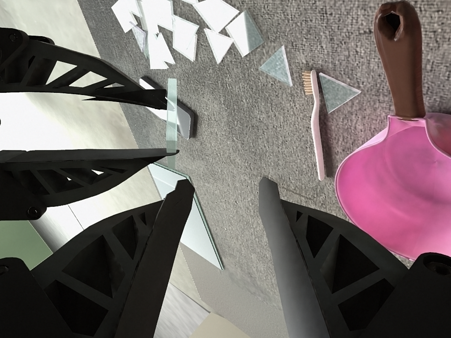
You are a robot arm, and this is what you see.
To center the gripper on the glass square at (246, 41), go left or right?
For the glass square at (246, 41), it's right.

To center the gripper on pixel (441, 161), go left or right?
For pixel (441, 161), it's right.

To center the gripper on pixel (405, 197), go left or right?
For pixel (405, 197), it's right.

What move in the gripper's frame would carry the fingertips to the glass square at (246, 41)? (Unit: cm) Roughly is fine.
Move 4 centimetres right, 3 centimetres up and 41 centimetres forward.

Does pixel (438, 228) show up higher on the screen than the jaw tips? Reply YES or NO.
NO.

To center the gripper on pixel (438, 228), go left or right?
For pixel (438, 228), it's right.

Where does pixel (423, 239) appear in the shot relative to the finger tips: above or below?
Pixel (423, 239) appears below the finger tips in the shot.

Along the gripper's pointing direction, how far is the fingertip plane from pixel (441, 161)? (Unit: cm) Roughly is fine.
About 26 centimetres, forward only.

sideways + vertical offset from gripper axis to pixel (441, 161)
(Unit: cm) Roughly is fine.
To line the gripper up with pixel (441, 161) in its own frame, it should move 26 centimetres right and 9 centimetres down.

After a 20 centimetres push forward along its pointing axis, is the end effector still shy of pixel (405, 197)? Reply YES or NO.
YES

